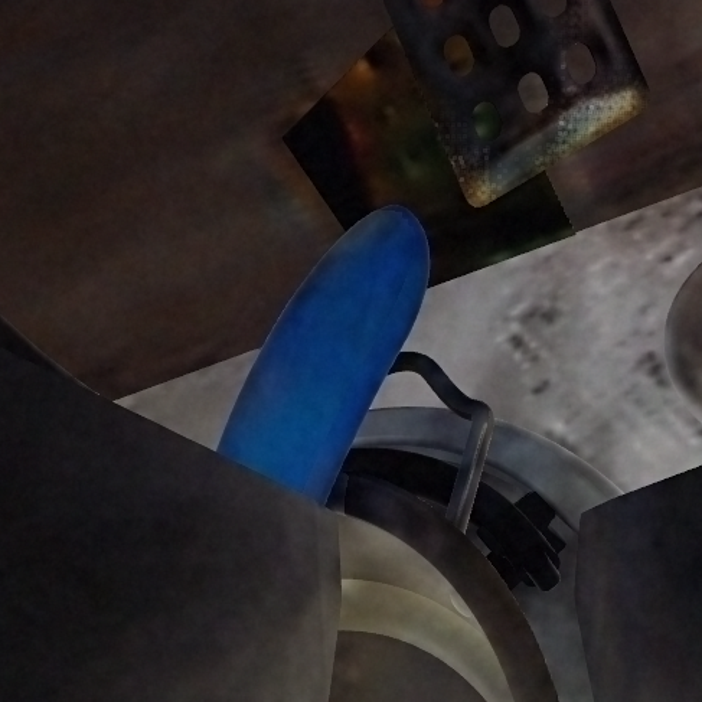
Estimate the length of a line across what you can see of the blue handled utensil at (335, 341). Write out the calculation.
True span ≈ 1.7 cm
Endpoints: (281, 315), (389, 368)
Apparent span = √((389 − 281)² + (368 − 315)²) = 120 px
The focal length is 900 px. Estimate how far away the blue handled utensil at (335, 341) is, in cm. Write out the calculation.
Depth = focal length × true span ÷ apparent span = 900 × 1.7 ÷ 120 = 12.8 cm
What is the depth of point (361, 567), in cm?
13.4
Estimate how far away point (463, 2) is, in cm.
11.9
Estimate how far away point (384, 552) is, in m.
0.124
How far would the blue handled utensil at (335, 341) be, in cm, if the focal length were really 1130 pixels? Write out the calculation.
Depth = focal length × true span ÷ apparent span = 1130 × 1.7 ÷ 120 = 16.0 cm
